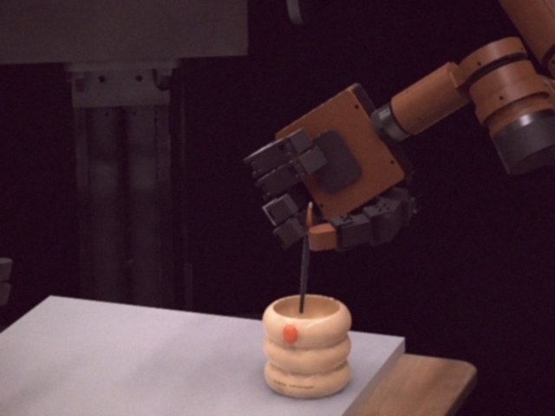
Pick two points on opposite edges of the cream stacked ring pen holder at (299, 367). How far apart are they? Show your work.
Real size ~ 10.4 cm
Opposite edges: (262, 345), (351, 345)
Apparent size = 351 - 262 = 89 px
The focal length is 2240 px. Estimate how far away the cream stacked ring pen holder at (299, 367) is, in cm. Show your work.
Depth = focal length * real size / apparent size = 2240 * 10.4 / 89 = 261.8 cm
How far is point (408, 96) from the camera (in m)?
2.597
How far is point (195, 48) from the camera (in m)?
2.994
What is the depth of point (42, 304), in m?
2.950
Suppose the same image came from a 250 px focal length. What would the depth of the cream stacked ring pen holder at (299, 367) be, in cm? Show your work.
Depth = focal length * real size / apparent size = 250 * 10.4 / 89 = 29.2 cm
